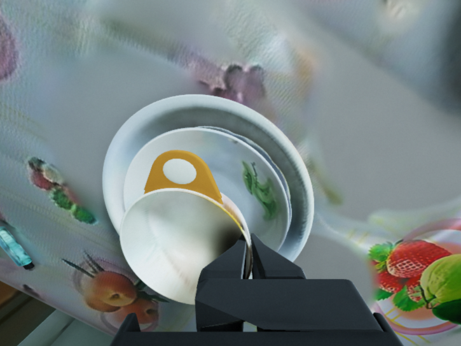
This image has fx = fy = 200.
### Is the cyan lighter near (13,243) less than 57 centimetres from the gripper's fingertips?
Yes

